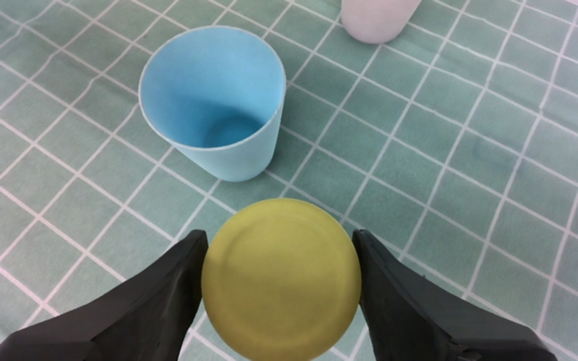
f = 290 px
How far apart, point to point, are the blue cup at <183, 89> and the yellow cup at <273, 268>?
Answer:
136 millimetres
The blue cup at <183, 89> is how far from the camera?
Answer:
185 millimetres
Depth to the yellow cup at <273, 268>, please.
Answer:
101 millimetres
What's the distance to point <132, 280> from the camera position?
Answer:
84 millimetres
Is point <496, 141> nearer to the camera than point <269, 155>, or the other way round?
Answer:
point <269, 155>
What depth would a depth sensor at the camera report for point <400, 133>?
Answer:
233 millimetres
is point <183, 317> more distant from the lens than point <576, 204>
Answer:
nope
